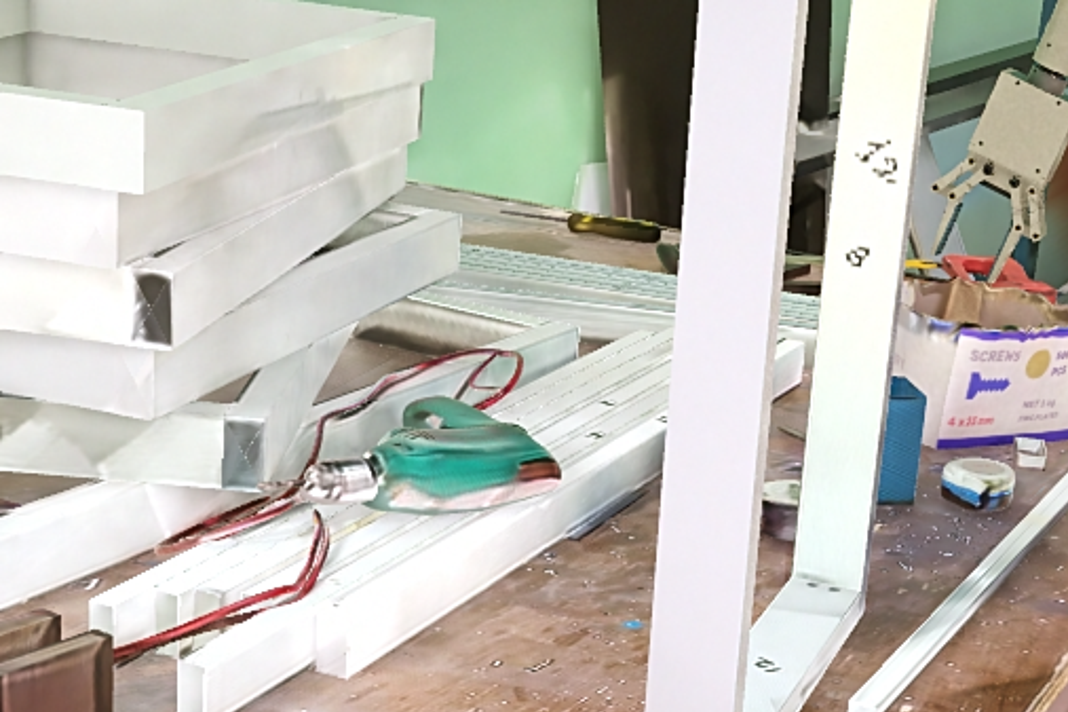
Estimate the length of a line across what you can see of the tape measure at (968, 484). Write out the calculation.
Physical size ~ 5.8 cm
Edge pixels: (941, 483), (1013, 487)
Apparent size = sqrt((1013 - 941)**2 + (487 - 483)**2) = 72 px
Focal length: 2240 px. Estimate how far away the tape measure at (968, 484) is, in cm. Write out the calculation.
Depth = focal length * physical size / apparent size = 2240 * 5.8 / 72 = 180.4 cm
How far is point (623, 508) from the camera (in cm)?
171.0
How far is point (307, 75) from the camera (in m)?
1.634
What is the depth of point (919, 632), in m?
1.505
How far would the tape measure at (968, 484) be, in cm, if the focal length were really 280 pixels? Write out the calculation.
Depth = focal length * physical size / apparent size = 280 * 5.8 / 72 = 22.6 cm
